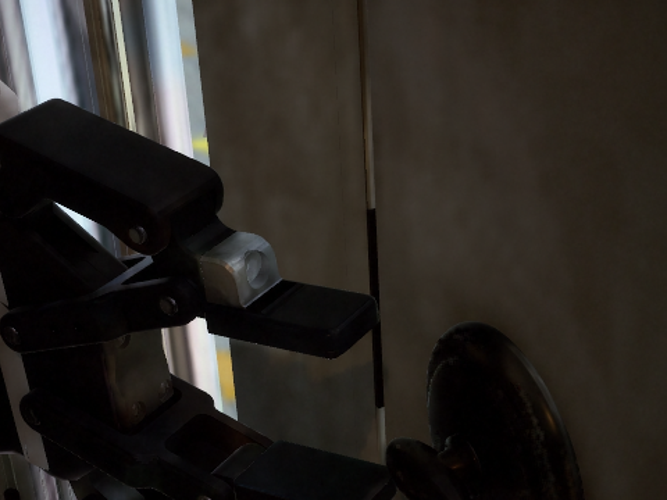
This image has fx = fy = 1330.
[request] camera to the surface at (605, 368) distance pls
Report lengths in mm. Answer in JSON.
[reply] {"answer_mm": 264}
[request] How much is the distance from the surface at (31, 128) to the surface at (20, 300) in mm? Answer in JSON.
[reply] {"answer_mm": 50}
[request] Give me the depth of the surface at (31, 128). Report lengths in mm. Answer in JSON.
[reply] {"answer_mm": 335}
[request] what is distance between the surface at (107, 138) and the surface at (459, 89)
Report lengths in mm. Answer in JSON.
[reply] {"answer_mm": 97}
[request] Which has the lower depth value, the surface at (555, 435) or the surface at (20, 300)? Answer in JSON.
[reply] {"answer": "surface at (555, 435)"}
[request] For this image, determine the depth of the surface at (459, 89). Report lengths in mm. Answer in JSON.
[reply] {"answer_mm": 288}
[request] How far away from the viewer does the surface at (107, 138) sit in mm? Answer in JSON.
[reply] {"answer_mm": 336}
